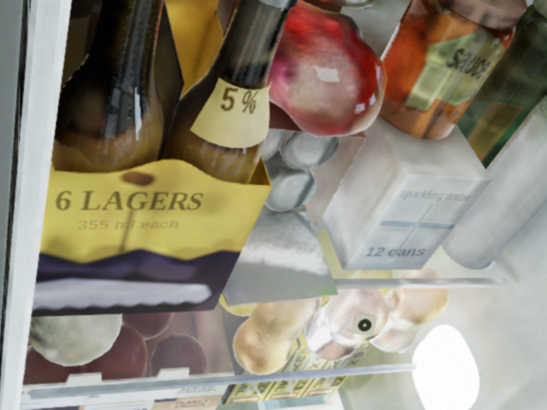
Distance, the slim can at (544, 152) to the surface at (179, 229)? Estimated: 11.5in.
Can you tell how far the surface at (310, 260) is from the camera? Estimated at 19.7in.
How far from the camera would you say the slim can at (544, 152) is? It's roughly 18.9in from the lens.
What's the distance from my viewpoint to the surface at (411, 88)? The surface at (411, 88) sits about 18.1in away.
